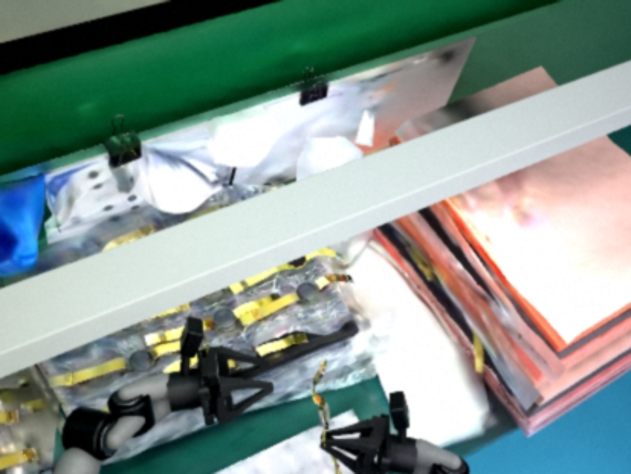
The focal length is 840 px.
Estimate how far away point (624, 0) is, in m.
1.870
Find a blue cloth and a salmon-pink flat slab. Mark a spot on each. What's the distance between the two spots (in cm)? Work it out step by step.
Blue cloth: pixel (9, 237), depth ≈ 129.8 cm
Salmon-pink flat slab: pixel (573, 376), depth ≈ 145.1 cm
Gap in the image plane ≈ 94.7 cm
Depth gap = 145.1 - 129.8 = 15.3 cm
Straight-line distance = √(gap in the image plane² + depth gap²) = √(94.7² + 15.3²) = 95.9 cm
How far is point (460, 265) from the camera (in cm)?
145.3
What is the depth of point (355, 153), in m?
1.626
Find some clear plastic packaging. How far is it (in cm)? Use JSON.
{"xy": [338, 305], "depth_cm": 150.9}
